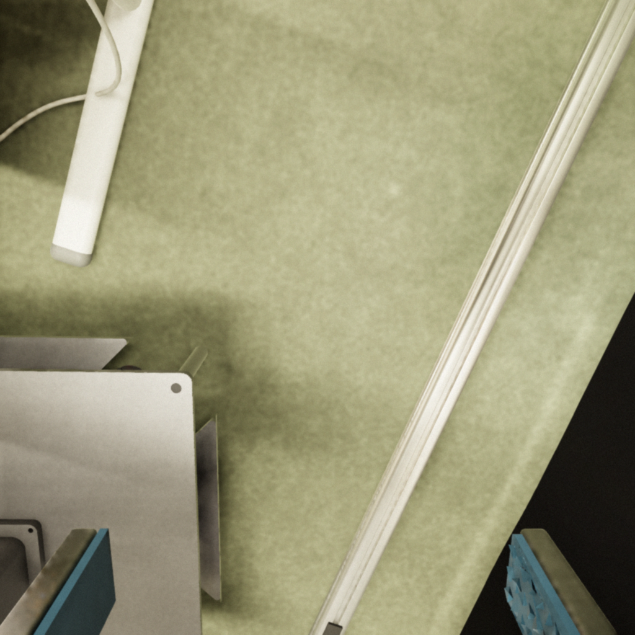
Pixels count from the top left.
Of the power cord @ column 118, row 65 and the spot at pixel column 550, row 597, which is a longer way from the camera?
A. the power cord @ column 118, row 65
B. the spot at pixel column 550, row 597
A
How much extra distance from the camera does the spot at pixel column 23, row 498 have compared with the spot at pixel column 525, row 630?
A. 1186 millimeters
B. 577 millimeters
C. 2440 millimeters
B
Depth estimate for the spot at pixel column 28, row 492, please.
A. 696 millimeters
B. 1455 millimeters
A
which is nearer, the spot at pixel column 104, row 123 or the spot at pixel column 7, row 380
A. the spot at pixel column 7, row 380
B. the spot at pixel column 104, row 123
A
